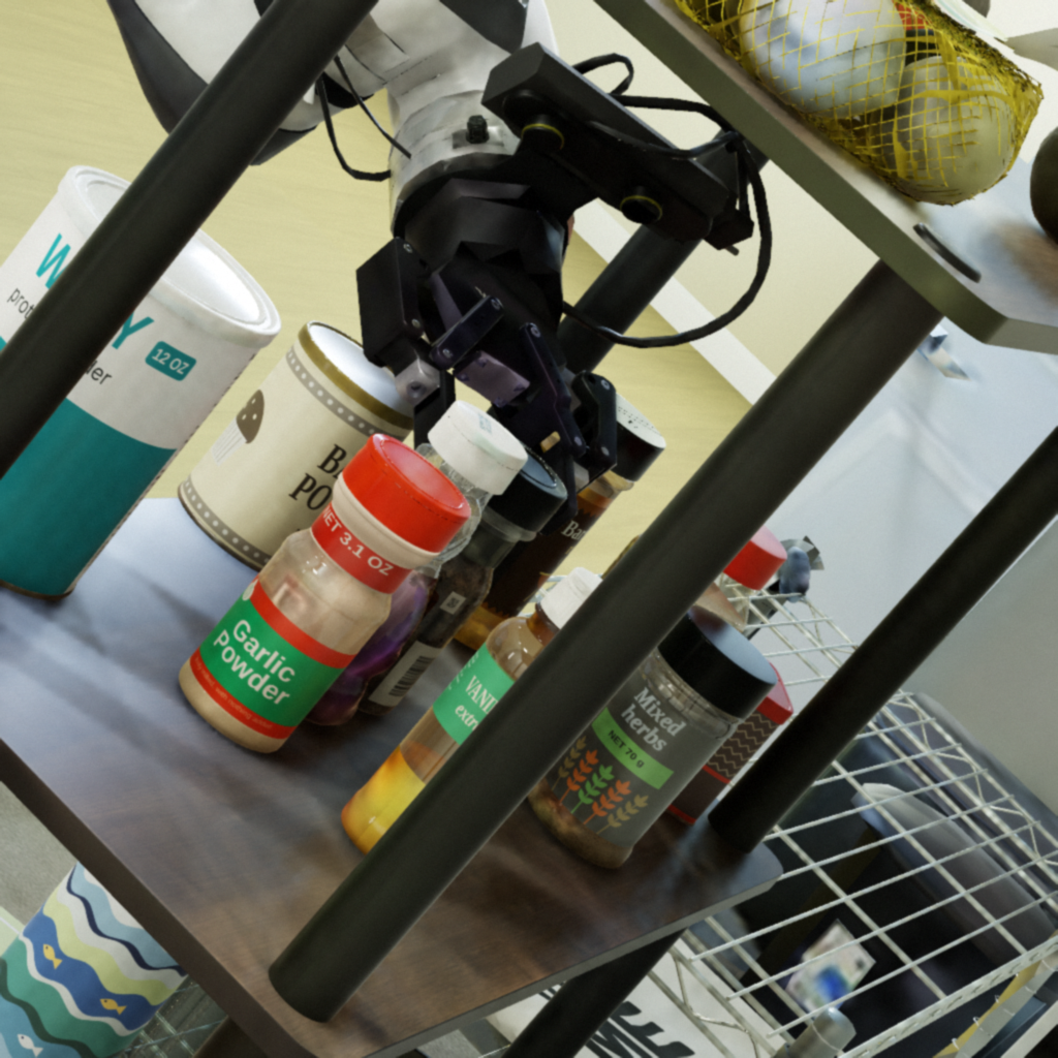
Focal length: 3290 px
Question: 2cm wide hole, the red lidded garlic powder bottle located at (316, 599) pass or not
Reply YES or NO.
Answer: NO

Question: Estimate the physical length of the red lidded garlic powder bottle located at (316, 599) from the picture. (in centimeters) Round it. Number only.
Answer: 11

